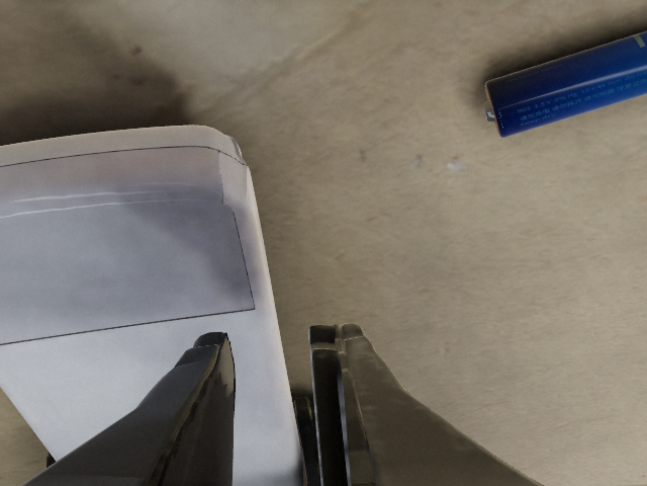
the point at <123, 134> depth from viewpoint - 143mm
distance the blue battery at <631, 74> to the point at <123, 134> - 84mm
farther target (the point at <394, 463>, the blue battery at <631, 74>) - the blue battery at <631, 74>
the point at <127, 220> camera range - 140mm
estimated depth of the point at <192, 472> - 111mm
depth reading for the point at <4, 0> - 143mm
